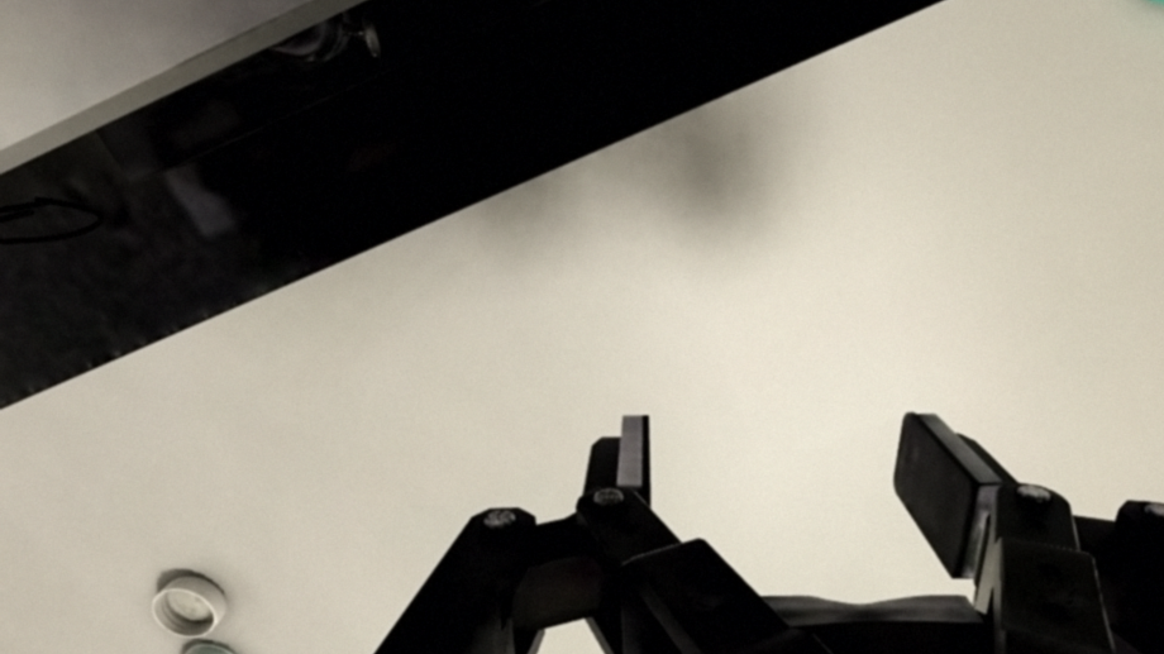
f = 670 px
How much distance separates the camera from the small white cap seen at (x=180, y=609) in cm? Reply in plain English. The depth is 31.3 cm.
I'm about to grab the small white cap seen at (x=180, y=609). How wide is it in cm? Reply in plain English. roughly 3.0 cm
